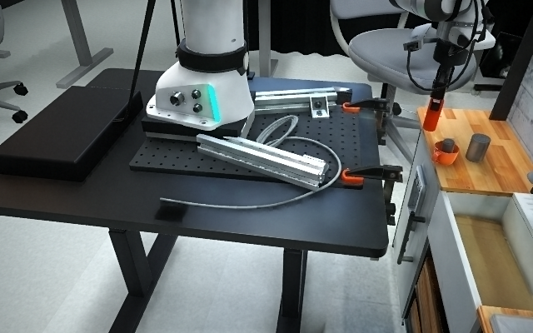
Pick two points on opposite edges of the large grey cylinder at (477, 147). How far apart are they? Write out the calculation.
Actual size ≈ 7.4 cm
Edge pixels: (473, 162), (482, 134)
Size in the image = √((482 − 473)² + (162 − 134)²) = 29 px
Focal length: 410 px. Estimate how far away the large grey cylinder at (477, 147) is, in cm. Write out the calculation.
Distance = focal length × actual size ÷ size in the image = 410 × 7.4 ÷ 29 = 104.6 cm
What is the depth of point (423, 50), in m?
1.742
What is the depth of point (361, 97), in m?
1.052
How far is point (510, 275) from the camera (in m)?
0.875
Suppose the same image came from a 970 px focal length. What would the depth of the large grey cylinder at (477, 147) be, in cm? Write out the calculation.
Distance = focal length × actual size ÷ size in the image = 970 × 7.4 ÷ 29 = 247.5 cm
